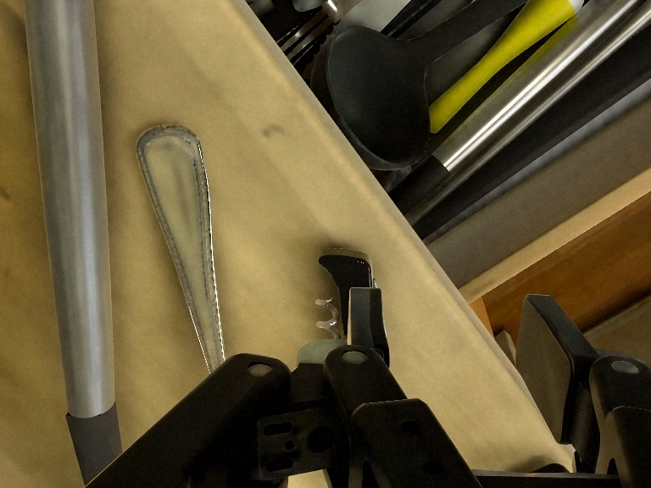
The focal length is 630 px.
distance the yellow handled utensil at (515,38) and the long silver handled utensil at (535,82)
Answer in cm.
3.0 cm

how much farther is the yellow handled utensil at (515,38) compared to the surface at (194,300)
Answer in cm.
11.4 cm

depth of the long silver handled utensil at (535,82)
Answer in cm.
34.6 cm

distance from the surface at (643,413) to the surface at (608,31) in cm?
30.4 cm

